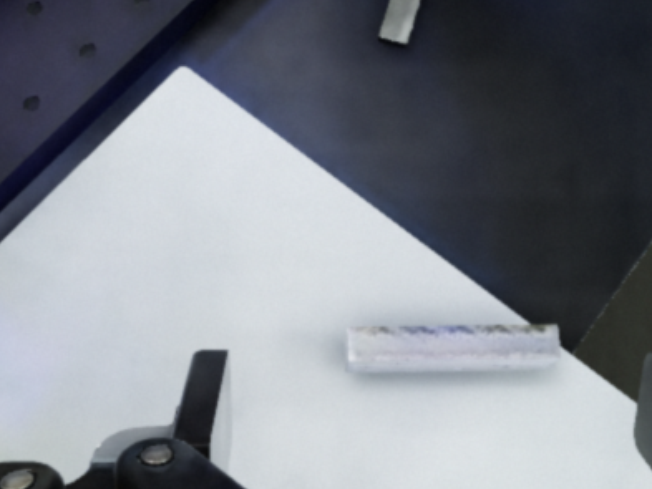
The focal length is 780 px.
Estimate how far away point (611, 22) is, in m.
0.28
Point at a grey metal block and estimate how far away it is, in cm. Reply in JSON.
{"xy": [415, 342], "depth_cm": 21.8}
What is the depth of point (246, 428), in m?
0.23
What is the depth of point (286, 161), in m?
0.25
